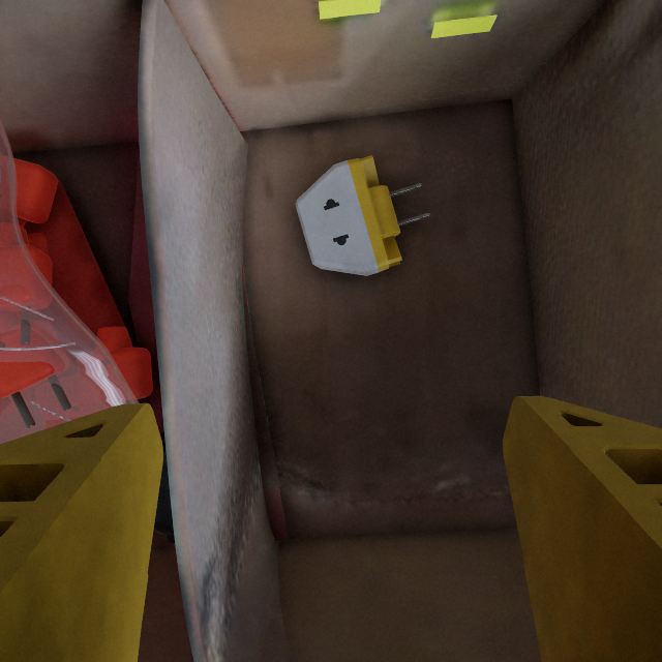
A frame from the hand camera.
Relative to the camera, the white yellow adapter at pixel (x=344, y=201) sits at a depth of 264 millimeters.
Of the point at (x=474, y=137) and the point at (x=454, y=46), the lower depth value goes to the point at (x=454, y=46).
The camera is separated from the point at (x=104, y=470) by 70 millimeters.
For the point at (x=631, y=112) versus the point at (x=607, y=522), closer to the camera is the point at (x=607, y=522).
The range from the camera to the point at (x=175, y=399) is 169 millimeters.
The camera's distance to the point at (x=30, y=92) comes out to 228 millimeters.
